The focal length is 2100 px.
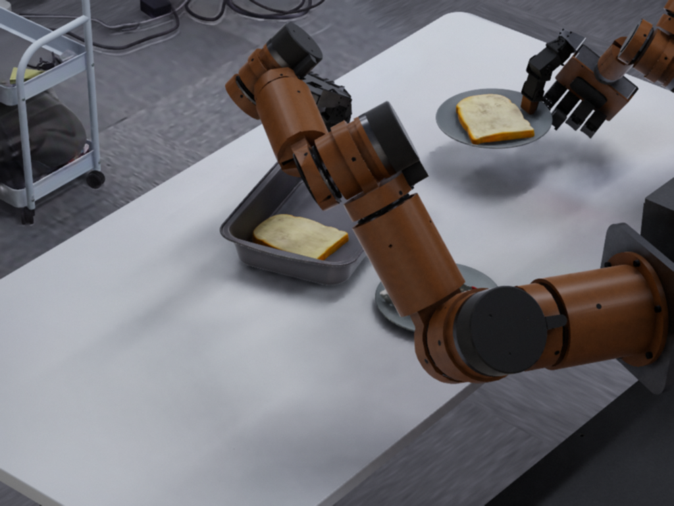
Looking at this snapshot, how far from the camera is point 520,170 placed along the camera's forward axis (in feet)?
12.26

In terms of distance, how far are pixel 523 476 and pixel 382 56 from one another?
0.95m

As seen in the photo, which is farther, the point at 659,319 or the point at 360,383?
the point at 360,383

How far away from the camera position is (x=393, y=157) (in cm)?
296.4

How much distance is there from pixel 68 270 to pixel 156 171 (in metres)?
1.69

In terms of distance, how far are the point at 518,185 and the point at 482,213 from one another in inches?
4.52

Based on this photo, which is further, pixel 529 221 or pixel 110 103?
pixel 110 103

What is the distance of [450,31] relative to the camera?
13.681 feet

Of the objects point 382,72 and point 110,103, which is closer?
point 382,72

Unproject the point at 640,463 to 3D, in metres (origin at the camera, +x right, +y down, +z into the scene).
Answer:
(0.519, 0.360, 3.592)

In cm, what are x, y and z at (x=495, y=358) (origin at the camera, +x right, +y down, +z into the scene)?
(21.7, 14.4, 287.3)

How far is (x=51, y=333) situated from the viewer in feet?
10.87

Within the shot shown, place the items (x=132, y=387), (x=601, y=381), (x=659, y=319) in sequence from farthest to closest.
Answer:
(x=601, y=381) → (x=132, y=387) → (x=659, y=319)

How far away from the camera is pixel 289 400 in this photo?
317.6cm

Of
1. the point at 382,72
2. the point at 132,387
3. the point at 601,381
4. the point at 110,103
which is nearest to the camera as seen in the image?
the point at 132,387

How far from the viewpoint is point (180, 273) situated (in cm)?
345.6

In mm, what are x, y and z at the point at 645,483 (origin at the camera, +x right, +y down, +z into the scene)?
(521, 390, 3547)

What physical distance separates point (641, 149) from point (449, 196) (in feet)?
1.28

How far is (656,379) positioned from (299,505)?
1.803 feet

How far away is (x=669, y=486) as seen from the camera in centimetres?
354.2

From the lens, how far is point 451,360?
292.5 cm

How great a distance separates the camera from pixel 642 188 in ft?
12.10

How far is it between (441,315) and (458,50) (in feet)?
4.14
